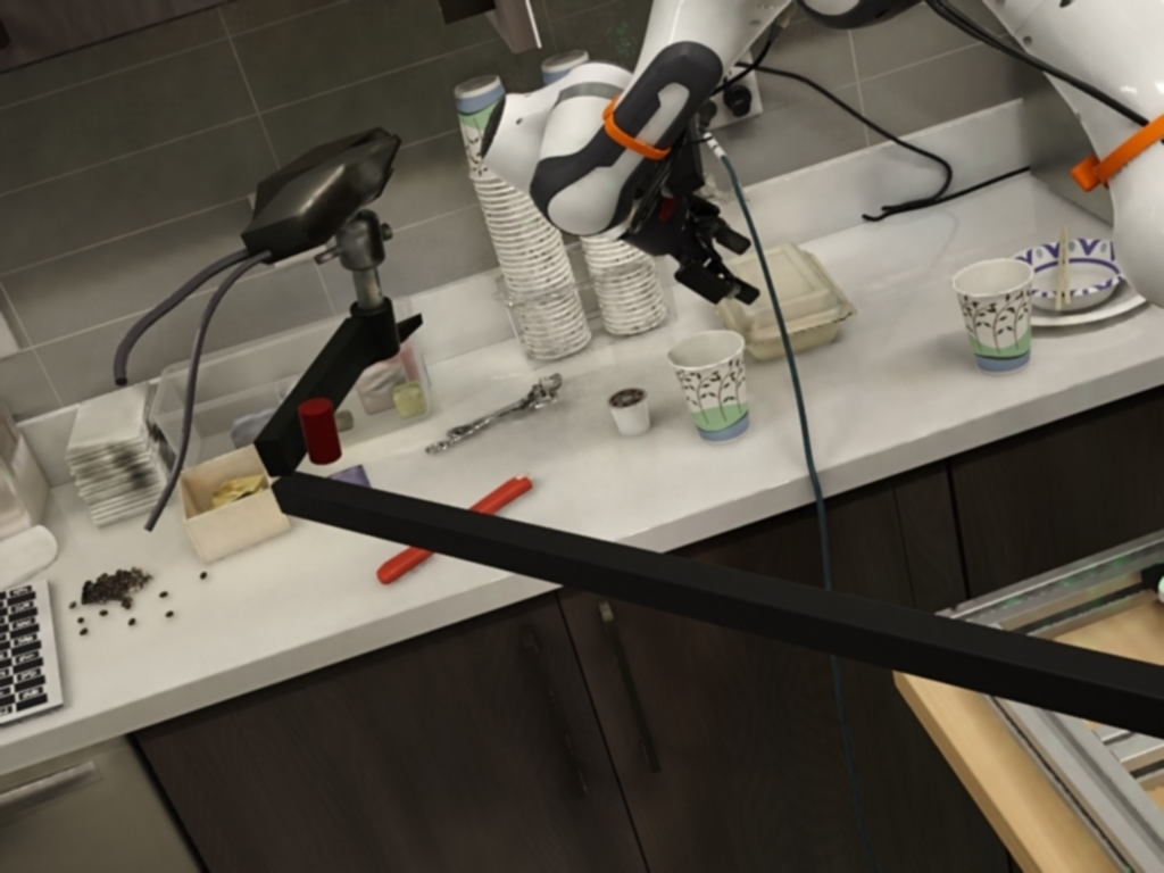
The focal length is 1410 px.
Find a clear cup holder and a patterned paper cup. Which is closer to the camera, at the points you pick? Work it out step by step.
Clear cup holder: pixel (539, 334), depth ≈ 191.8 cm
Patterned paper cup: pixel (713, 358), depth ≈ 166.2 cm
Depths: 166.2 < 191.8
Closer to the camera: patterned paper cup
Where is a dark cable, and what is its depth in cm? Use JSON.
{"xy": [808, 451], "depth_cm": 155.0}
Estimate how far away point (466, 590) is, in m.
1.527
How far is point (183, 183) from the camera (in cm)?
188.2
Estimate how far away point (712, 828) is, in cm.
177.0
